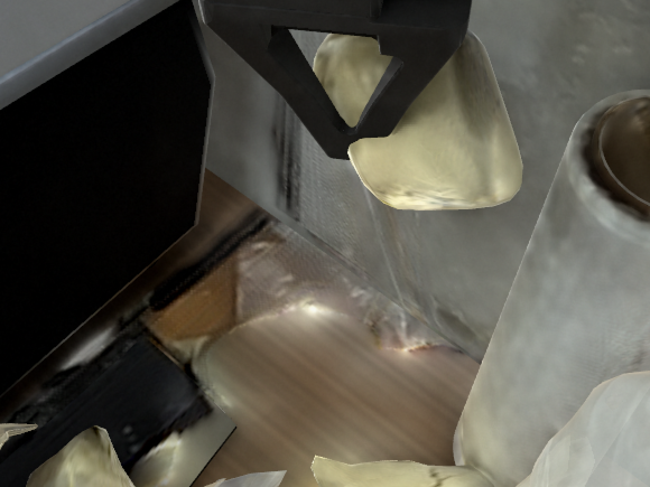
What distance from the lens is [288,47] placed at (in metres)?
0.283

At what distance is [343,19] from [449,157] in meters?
0.073

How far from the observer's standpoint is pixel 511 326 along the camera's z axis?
0.385 metres

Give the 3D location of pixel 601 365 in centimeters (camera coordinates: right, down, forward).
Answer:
(9.6, 4.2, 35.6)

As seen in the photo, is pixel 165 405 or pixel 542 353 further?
pixel 165 405

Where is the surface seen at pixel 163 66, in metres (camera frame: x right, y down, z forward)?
(-0.066, -0.073, 0.425)

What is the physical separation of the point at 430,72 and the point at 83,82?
0.171 metres

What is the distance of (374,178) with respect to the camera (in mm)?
312

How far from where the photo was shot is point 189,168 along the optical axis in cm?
48.8

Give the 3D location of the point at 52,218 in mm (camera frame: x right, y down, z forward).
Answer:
(-111, -10, 422)

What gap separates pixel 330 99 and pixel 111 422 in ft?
0.774

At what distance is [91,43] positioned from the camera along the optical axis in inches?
14.61

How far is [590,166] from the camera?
31.4 cm

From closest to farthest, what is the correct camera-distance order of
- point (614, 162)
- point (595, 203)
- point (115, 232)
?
point (595, 203) < point (614, 162) < point (115, 232)

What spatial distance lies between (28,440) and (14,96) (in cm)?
18.2

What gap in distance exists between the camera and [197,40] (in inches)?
17.12

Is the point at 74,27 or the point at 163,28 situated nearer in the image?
the point at 74,27

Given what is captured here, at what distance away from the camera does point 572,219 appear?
12.67 inches

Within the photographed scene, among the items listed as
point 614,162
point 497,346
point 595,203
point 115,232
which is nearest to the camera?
point 595,203

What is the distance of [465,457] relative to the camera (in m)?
0.463

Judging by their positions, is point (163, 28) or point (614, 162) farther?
point (163, 28)

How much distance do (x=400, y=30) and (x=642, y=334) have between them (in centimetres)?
14.8

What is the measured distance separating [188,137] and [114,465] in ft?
0.505
